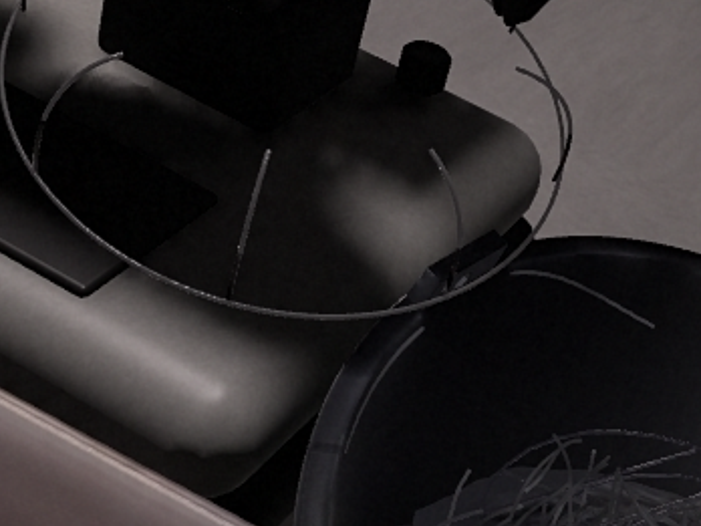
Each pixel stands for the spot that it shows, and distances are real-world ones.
How far are the point at (x=577, y=462) and the point at (x=327, y=164) from each other?
approx 42.1 cm

Check whether the distance from the camera to the point at (x=480, y=351) exceeds 210 cm. Answer yes or no.
no

Quick one: the point at (x=327, y=164) or the point at (x=573, y=462), which is farther out from the camera?
the point at (x=327, y=164)

